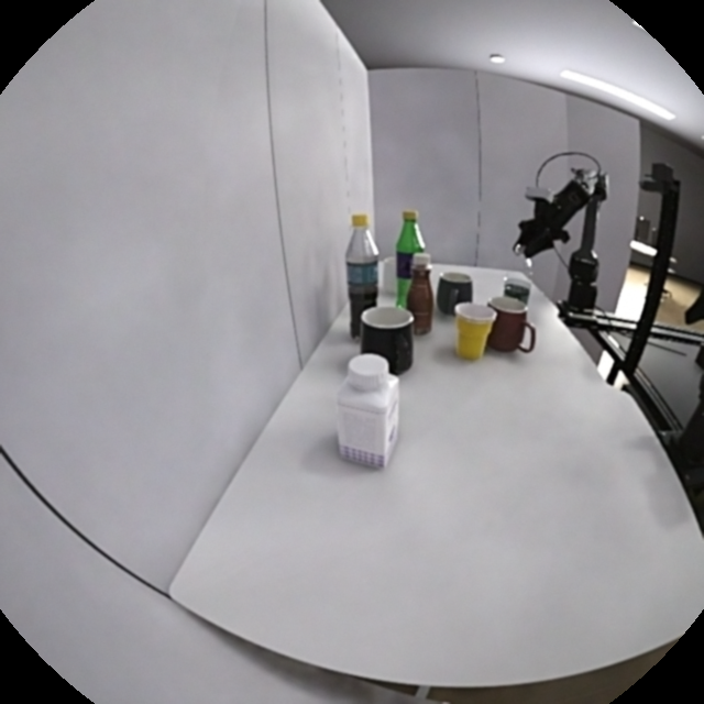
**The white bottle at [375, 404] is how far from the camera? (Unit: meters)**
0.284 metres

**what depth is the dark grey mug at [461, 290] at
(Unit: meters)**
0.640 metres

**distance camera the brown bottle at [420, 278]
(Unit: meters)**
0.545 metres

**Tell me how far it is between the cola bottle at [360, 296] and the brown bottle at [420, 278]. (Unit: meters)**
0.121 metres

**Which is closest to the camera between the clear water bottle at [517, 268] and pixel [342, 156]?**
the clear water bottle at [517, 268]

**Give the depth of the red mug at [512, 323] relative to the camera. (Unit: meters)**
0.491 metres

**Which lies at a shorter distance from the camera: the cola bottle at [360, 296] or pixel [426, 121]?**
the cola bottle at [360, 296]

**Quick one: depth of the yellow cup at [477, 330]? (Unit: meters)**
0.476 metres

